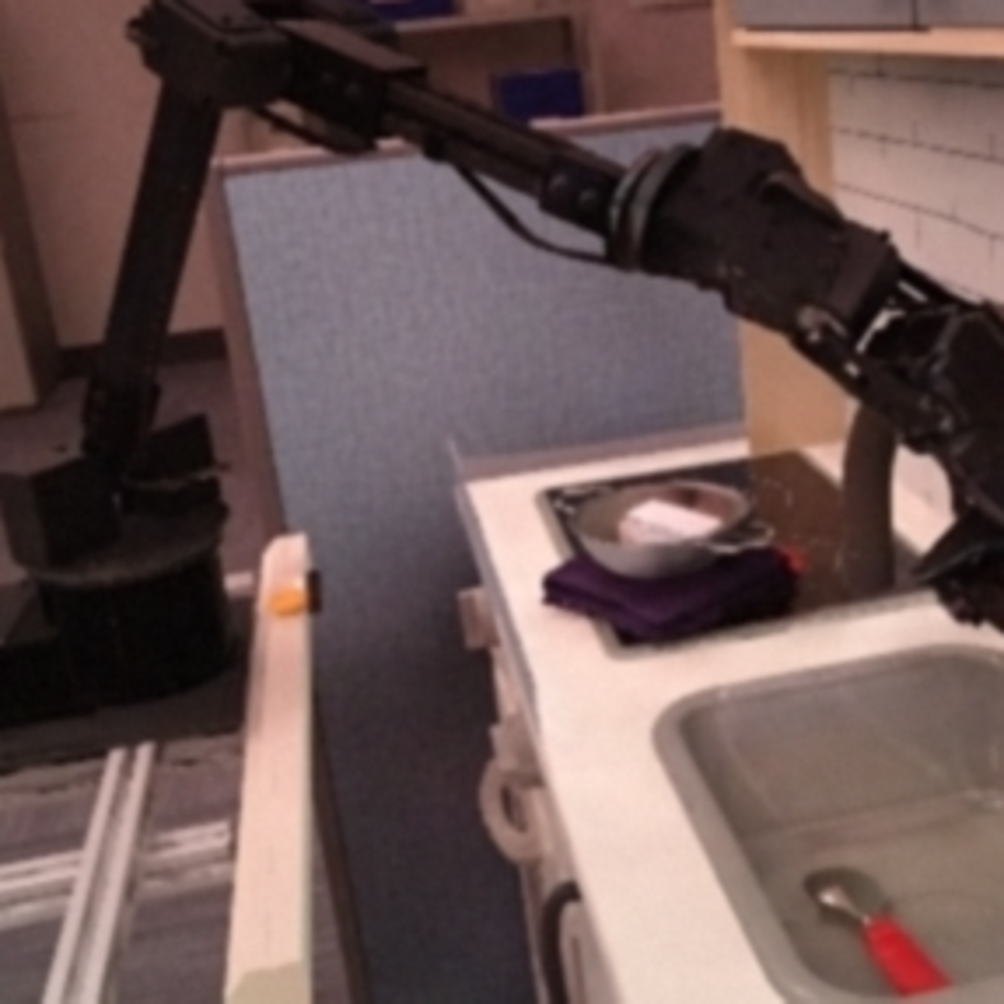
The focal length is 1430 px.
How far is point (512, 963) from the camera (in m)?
1.230
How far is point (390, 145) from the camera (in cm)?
102.0
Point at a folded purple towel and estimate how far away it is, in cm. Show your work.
Location: (638, 610)
Opposite edges: (543, 601), (776, 592)
Span in pixels = sqrt((776 - 543)^2 + (601 - 592)^2) = 233 px
True span ≈ 12.8 cm
Distance = focal length * true span / span in pixels = 1430 * 12.8 / 233 = 78.6 cm
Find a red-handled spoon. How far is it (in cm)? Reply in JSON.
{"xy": [844, 893], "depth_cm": 60.5}
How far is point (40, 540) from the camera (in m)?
0.672
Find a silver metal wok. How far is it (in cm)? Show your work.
Location: (592, 526)
Opposite edges: (570, 529), (772, 529)
Span in pixels = 772 - 570 = 202 px
True span ≈ 10.8 cm
Distance = focal length * true span / span in pixels = 1430 * 10.8 / 202 = 76.5 cm
